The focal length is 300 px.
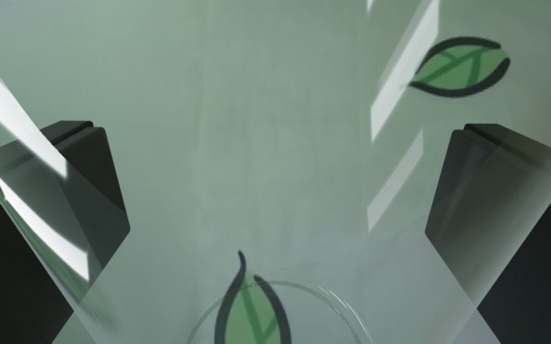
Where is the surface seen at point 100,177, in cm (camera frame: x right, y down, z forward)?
(-3.5, 0.1, 6.2)

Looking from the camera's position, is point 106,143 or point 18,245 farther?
point 106,143

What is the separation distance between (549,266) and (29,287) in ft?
0.236

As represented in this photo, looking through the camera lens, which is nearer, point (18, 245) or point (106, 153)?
point (18, 245)

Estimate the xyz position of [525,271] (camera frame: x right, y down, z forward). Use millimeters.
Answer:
(36, 14, 44)

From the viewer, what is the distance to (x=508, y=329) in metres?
0.047

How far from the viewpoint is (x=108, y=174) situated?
64mm

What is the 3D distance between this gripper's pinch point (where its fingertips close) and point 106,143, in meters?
0.037

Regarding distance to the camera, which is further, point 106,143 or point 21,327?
point 106,143

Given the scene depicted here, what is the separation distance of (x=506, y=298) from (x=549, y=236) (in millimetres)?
13

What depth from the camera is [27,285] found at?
0.143 ft

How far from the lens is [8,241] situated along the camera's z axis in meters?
0.040

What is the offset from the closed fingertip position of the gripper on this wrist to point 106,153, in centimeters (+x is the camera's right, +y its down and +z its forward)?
(-3.6, -0.6, -0.5)

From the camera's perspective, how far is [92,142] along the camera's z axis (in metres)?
0.059

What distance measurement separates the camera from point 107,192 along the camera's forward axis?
6.4 cm

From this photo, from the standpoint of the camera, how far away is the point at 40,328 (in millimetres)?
46

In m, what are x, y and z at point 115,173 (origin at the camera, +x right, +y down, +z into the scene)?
(-0.035, 0.000, 0.067)

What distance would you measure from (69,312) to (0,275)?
17mm

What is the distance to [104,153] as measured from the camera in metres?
0.063

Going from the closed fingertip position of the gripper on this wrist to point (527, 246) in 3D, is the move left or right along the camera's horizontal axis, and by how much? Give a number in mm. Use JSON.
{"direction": "right", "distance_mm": 36}

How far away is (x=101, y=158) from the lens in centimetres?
6.2
